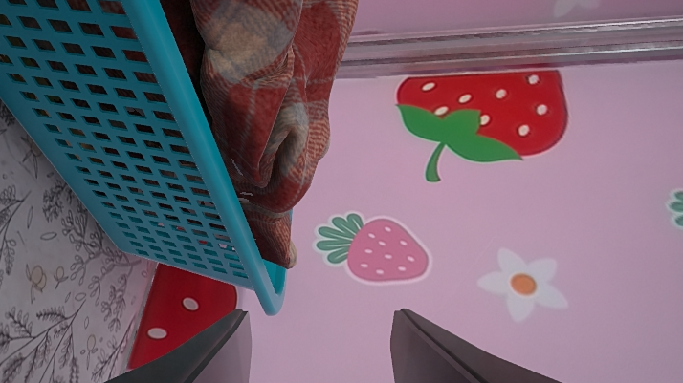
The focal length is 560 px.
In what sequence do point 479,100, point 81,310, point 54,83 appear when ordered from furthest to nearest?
point 479,100
point 81,310
point 54,83

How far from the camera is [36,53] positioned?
21.4 cm

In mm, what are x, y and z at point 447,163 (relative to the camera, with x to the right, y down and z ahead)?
(98, -26, 533)

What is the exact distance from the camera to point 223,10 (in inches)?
7.98

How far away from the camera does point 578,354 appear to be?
402mm

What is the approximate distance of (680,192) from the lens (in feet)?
1.608

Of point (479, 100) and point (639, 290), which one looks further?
point (479, 100)

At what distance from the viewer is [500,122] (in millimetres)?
565

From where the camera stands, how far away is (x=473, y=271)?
0.452 metres

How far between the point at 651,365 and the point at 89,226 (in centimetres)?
37.6

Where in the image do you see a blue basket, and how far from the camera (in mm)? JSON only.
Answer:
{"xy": [189, 113], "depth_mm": 204}

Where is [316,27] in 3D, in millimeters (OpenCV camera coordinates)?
(-13, -83, 279)

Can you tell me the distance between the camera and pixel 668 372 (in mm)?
390

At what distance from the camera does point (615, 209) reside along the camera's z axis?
0.483m

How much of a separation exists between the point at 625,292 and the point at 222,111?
13.53 inches

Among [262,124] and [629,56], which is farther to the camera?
[629,56]

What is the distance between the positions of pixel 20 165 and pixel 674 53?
2.016 ft
